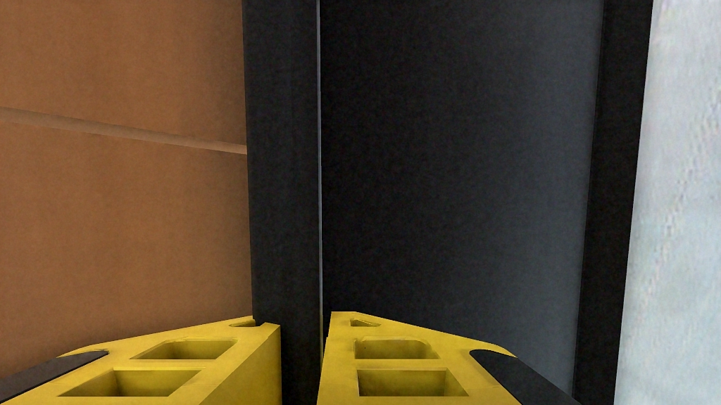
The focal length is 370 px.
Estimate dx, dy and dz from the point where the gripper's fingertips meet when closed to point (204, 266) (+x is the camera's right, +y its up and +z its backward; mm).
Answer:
(-26, 14, -5)

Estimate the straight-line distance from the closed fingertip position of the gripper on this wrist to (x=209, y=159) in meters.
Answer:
0.047

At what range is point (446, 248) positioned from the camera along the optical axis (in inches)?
4.99

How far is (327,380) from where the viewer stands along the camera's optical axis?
4.0 centimetres

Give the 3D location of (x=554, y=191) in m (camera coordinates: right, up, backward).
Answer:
(0.099, 0.006, -0.188)

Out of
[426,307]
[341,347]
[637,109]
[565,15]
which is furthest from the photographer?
[637,109]

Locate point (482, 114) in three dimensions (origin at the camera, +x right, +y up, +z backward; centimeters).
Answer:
(4.5, 3.2, -13.4)

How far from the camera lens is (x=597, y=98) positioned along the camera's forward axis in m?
0.218

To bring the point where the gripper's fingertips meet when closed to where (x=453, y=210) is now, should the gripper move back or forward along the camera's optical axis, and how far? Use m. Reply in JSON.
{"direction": "forward", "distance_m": 0.047}

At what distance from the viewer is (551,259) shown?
19.4 cm

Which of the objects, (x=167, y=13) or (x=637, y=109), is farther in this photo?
(x=637, y=109)

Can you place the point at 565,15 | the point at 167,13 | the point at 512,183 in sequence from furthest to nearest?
the point at 565,15 → the point at 512,183 → the point at 167,13

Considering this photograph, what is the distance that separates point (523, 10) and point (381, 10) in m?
0.084

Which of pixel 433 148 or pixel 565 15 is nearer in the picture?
pixel 433 148

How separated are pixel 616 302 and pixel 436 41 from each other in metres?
0.210

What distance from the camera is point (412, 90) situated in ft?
0.351

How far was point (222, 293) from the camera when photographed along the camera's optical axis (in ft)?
0.295

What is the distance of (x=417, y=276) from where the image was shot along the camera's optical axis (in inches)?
4.62

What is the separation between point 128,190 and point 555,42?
0.184 meters

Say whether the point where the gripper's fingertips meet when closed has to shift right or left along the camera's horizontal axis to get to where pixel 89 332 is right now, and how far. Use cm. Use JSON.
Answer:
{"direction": "left", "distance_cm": 4.0}

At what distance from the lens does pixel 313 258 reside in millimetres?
63

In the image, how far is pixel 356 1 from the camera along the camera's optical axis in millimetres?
90

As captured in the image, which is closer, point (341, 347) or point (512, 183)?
point (341, 347)

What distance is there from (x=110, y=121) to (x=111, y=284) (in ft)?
0.100

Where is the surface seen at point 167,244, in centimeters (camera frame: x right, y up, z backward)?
(-4.1, -0.9, -7.8)

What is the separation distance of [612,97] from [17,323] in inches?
10.64
